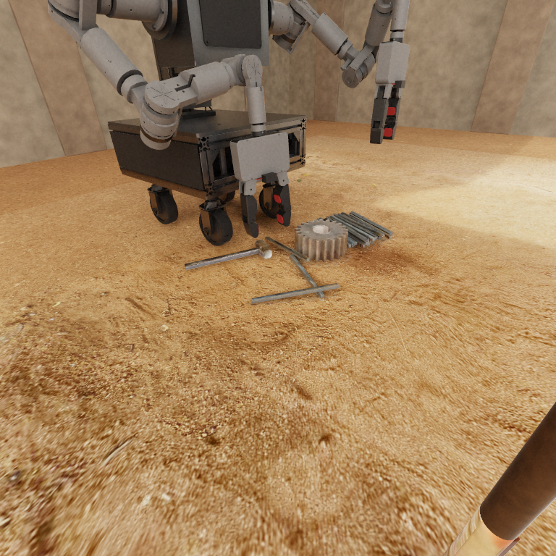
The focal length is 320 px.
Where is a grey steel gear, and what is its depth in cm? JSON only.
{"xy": [329, 243], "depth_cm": 103.6}
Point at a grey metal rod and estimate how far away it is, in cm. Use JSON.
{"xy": [321, 289], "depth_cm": 89.0}
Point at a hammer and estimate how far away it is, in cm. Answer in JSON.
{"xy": [260, 245], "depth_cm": 108.7}
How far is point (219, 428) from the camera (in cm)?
55.1
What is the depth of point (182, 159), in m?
0.94
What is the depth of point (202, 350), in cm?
72.2
